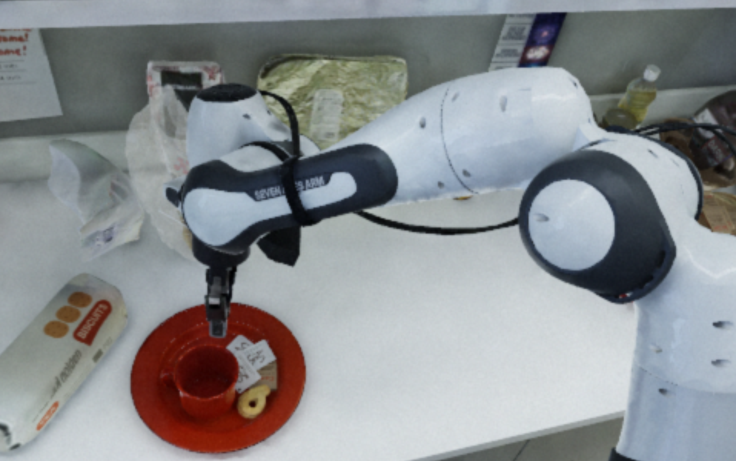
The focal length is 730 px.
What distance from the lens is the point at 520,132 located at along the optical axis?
600 millimetres

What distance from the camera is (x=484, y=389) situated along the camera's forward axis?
1.182 meters

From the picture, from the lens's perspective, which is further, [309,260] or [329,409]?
[309,260]

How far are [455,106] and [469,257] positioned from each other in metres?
0.752

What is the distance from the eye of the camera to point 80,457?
103.1 centimetres

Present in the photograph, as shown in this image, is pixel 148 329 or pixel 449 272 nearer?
pixel 148 329

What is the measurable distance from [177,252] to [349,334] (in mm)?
334

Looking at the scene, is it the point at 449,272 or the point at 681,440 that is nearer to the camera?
the point at 681,440

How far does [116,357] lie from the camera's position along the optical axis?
1136 millimetres

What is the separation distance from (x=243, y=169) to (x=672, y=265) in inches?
16.57

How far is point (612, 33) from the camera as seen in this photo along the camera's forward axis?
145.4cm

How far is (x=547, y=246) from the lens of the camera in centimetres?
53.9

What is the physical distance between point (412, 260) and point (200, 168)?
2.123 ft

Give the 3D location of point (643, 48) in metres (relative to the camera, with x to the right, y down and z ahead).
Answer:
(0.579, -0.383, 1.512)

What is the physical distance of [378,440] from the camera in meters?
1.103

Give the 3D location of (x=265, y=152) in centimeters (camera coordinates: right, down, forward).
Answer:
(-11.0, -8.3, 78.9)

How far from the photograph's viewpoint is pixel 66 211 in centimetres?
130.4

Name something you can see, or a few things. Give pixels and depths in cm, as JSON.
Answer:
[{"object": "red cup", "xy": [208, 371], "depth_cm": 112.5}, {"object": "biscuit packet", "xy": [31, 392], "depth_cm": 100.6}, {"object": "red plate", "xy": [245, 318], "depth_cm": 119.0}, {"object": "translucent plastic packaging", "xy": [122, 215], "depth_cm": 116.7}]
